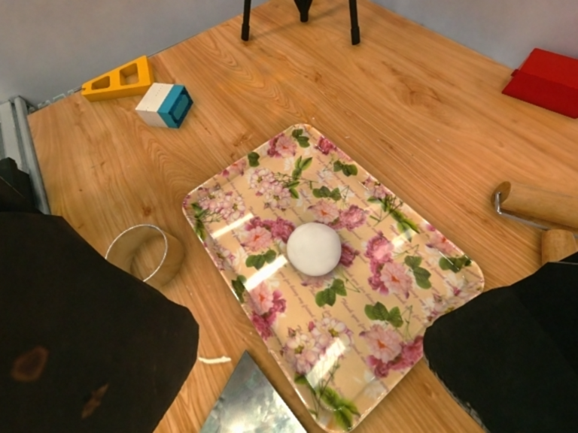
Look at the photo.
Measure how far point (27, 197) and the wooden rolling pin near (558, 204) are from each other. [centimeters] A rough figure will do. 67 centimeters
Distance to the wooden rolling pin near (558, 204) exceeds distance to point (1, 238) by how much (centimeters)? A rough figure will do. 20 centimeters
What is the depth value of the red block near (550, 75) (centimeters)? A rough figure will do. 30 centimeters
